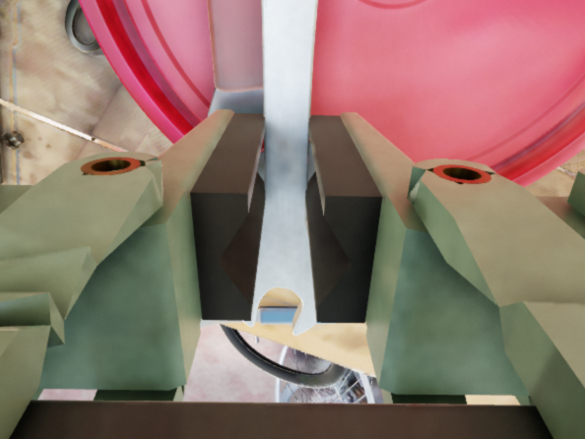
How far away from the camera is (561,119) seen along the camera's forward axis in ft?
0.458

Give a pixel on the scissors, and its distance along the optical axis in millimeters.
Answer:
(69,21), 296 millimeters

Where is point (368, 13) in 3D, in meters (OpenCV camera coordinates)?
(0.024, -0.064, 0.126)

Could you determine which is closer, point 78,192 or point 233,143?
point 78,192

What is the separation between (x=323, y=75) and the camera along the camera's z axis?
13.3cm

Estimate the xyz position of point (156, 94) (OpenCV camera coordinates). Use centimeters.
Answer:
(-4.5, -4.1, 13.4)

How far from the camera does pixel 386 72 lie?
0.436 ft

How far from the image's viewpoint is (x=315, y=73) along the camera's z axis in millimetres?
133

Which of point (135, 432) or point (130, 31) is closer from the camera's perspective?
point (135, 432)

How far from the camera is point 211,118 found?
8.7cm

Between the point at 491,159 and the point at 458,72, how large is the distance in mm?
34

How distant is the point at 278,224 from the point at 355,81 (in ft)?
0.197

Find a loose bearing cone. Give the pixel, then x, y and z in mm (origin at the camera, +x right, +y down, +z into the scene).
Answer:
[17, 139], at (-224, -65, 328)

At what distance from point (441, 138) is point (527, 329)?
0.427 feet

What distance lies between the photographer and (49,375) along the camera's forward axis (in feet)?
0.165

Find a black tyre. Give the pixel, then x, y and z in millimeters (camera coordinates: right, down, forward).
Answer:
[329, 379], at (113, 493, 1239)

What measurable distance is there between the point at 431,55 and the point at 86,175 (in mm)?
122

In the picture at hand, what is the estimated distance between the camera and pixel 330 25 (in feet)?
0.416

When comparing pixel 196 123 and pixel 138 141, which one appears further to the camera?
pixel 138 141

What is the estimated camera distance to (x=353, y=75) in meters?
0.133
